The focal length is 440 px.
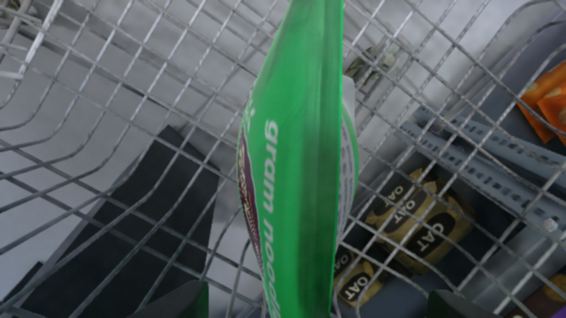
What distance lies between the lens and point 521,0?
0.862 m

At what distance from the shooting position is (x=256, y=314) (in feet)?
2.846

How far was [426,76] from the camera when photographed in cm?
88.8

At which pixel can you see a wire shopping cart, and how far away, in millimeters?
(25, 11), 375 millimeters

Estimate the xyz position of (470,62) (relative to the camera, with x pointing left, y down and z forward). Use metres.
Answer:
(-0.380, -0.197, 0.888)

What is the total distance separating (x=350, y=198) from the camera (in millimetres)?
235

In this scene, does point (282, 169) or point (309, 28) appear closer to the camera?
point (309, 28)

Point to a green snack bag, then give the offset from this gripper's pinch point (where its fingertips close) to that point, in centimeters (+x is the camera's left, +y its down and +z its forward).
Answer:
(299, 224), offset (0.3, -1.5, 3.5)

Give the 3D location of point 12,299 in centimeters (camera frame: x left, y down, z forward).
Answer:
(13.6, 7.1, 22.0)

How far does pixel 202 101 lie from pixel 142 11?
19.4cm

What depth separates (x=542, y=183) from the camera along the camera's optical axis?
544 millimetres

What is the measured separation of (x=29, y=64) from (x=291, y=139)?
33.6 cm

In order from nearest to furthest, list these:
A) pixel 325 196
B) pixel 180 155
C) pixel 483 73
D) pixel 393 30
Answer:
1. pixel 325 196
2. pixel 393 30
3. pixel 180 155
4. pixel 483 73

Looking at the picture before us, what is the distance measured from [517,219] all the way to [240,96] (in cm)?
60.0

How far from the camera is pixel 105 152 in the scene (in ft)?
2.867

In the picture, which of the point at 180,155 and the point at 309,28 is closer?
the point at 309,28

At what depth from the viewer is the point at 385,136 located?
15.26 inches

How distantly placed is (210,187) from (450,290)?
53.0cm

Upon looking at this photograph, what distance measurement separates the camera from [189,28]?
371 mm
